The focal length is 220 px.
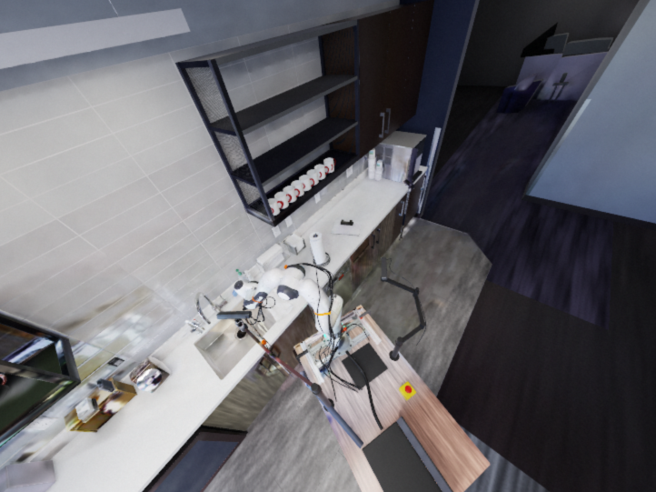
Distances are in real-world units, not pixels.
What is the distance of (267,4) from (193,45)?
1.771 feet

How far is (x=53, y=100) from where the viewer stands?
0.802 metres

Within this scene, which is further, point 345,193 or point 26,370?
point 345,193

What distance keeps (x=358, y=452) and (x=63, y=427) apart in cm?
177.2

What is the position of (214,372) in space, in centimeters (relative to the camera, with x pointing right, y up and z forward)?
(-79.7, -88.8, 146.2)

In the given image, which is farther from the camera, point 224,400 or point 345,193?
point 345,193

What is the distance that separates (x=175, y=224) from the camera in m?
1.305

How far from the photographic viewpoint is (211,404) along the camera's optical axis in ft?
4.369

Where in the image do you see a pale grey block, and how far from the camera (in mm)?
(7,482), 988 mm

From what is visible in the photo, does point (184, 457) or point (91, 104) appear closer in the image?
point (91, 104)

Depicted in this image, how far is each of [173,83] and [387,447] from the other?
216.6 centimetres

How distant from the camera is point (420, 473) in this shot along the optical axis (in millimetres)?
1063

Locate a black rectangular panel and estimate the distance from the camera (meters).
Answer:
(399,476), 1.062 meters

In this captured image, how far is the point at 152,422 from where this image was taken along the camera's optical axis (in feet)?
4.245

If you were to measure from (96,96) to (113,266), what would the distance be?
0.796 metres

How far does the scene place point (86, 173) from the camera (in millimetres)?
935

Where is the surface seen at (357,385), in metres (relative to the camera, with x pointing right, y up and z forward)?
(0.184, -0.891, 1.364)

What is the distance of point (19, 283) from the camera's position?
0.890 metres

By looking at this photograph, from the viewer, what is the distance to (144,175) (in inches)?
43.26
